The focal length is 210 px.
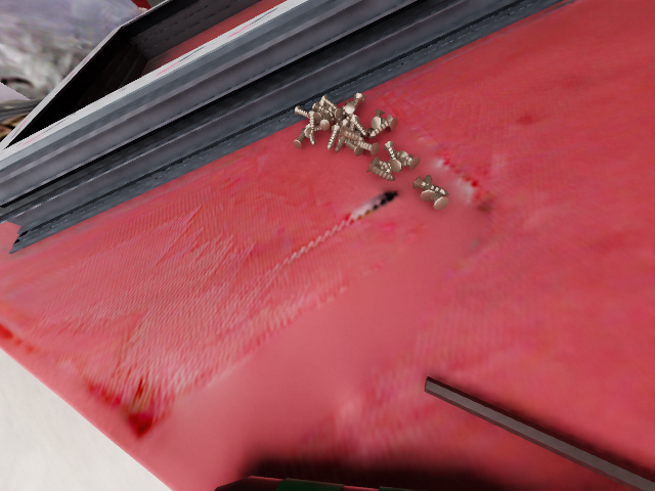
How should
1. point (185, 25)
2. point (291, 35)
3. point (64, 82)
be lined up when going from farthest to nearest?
point (185, 25), point (64, 82), point (291, 35)

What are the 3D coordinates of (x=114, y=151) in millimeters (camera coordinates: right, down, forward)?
(-208, -91, 204)

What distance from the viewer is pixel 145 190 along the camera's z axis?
21.3cm

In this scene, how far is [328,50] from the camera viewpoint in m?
0.181

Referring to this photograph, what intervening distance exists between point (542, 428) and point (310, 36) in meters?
0.262

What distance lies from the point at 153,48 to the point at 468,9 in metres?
0.665

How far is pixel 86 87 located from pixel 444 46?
1.733 ft

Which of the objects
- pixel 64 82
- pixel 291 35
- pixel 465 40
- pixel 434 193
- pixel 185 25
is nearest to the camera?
pixel 434 193

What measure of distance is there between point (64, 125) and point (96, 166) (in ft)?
0.118

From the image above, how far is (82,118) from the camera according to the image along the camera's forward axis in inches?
7.18

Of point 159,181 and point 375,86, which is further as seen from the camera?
point 159,181

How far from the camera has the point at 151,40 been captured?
482mm

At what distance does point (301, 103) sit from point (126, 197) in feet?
0.668

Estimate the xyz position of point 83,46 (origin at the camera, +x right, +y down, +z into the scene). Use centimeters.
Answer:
(-59.8, -48.8, 51.1)

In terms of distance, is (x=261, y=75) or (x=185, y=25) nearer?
(x=261, y=75)

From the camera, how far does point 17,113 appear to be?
0.379 metres

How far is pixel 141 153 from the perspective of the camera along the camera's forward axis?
20.0 centimetres

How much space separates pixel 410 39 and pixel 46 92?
0.836m

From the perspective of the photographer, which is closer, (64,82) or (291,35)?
(291,35)

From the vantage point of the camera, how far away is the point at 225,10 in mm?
470

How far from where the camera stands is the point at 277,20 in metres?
0.164

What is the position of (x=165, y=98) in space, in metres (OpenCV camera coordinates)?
(-0.133, -0.120, 0.171)

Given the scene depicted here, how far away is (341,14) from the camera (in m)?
0.162
